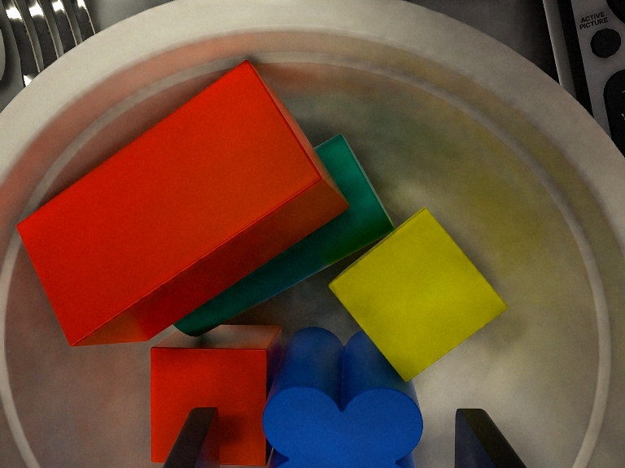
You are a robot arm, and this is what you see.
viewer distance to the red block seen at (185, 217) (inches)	4.3
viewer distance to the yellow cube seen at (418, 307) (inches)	5.2
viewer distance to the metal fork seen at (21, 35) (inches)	6.3
